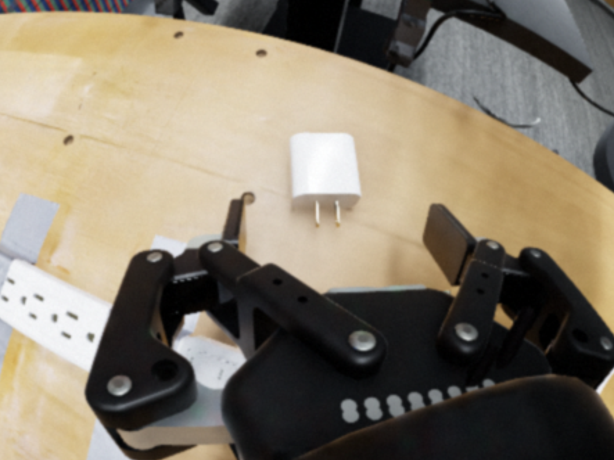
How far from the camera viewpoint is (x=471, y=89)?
1.263 metres

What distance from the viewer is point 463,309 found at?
78mm

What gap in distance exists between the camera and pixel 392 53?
0.867 feet

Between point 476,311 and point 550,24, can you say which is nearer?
point 476,311

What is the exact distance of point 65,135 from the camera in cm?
22.4

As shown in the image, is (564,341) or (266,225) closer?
(564,341)

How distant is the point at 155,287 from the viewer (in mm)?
86

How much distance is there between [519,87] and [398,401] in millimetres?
1742

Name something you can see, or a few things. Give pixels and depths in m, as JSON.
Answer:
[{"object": "white charger plug adapter", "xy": [312, 172], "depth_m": 0.203}]

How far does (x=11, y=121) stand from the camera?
8.75 inches

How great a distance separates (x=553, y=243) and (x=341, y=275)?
0.192 meters

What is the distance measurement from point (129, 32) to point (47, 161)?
14.6 cm

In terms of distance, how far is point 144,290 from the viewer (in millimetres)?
83

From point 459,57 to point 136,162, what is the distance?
5.052ft

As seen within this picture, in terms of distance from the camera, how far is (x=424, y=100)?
26.6cm

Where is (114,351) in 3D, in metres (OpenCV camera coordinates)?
(-0.042, 0.027, 0.064)

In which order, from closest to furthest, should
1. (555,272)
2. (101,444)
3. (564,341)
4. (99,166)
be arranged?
(564,341) → (555,272) → (101,444) → (99,166)

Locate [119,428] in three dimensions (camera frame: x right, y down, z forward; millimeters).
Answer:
(-38, 41, 55)
